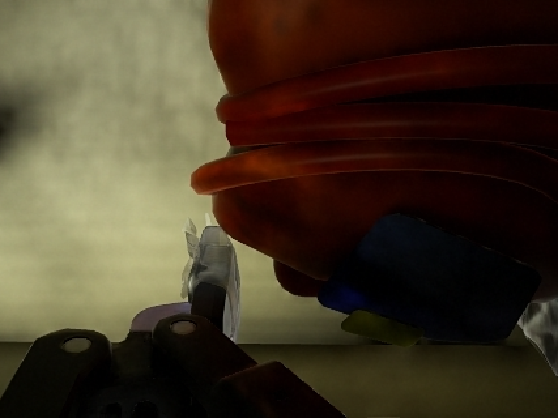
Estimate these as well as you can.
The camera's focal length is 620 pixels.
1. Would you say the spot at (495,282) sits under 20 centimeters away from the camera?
Yep
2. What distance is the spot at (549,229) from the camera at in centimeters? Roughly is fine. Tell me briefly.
I'd estimate 12 centimeters.
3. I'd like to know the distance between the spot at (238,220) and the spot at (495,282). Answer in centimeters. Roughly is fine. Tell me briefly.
6 centimeters
